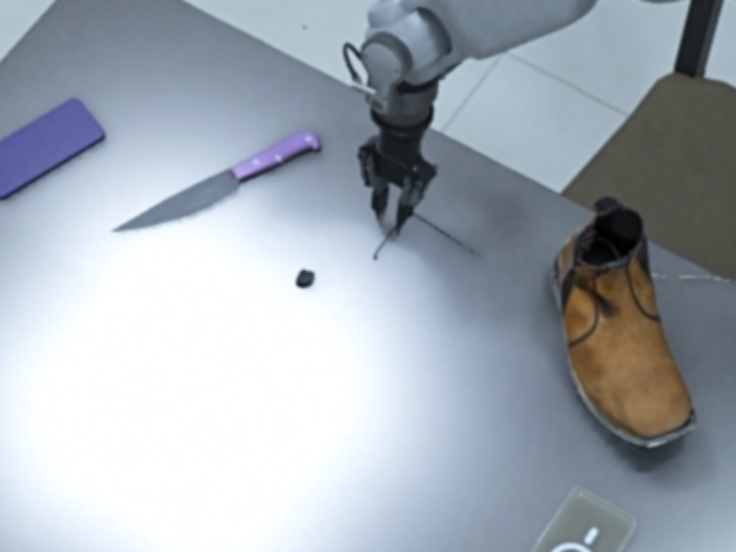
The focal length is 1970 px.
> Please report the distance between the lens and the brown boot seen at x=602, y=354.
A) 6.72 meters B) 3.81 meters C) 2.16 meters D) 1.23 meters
C
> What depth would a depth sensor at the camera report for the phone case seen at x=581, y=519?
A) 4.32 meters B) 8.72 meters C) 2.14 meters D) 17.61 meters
C
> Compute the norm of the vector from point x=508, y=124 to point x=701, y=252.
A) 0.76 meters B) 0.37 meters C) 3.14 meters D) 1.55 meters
A
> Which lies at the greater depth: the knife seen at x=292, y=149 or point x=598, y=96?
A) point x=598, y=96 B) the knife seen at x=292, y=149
A
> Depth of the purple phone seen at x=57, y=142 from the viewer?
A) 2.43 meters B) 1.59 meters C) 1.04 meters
A
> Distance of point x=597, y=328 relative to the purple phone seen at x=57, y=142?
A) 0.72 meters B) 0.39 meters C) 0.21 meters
A
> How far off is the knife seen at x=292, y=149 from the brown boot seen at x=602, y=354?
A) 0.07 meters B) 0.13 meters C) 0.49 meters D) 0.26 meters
C
